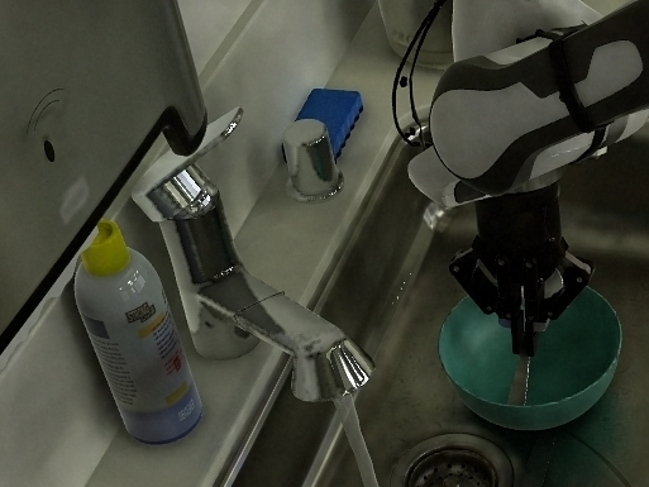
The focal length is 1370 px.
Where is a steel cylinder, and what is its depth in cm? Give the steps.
Pixel: (325, 184)
Opposite edges: (294, 121), (322, 203)
Span in pixels = sqrt((322 - 294)**2 + (203 - 121)**2) = 87 px
Real span ~ 8.0 cm
Depth = focal length * real span / span in pixels = 1370 * 8.0 / 87 = 126.0 cm
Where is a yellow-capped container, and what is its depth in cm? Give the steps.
Pixel: (128, 356)
Opposite edges: (98, 361), (178, 335)
Span in pixels = sqrt((178 - 98)**2 + (361 - 335)**2) = 84 px
Real span ~ 6.3 cm
Depth = focal length * real span / span in pixels = 1370 * 6.3 / 84 = 102.8 cm
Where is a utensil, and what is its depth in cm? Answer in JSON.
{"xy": [534, 483], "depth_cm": 122.8}
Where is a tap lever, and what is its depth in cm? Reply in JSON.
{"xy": [179, 178], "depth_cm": 104.5}
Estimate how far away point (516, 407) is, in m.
1.206
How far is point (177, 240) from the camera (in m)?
1.076
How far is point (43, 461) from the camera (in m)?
1.020
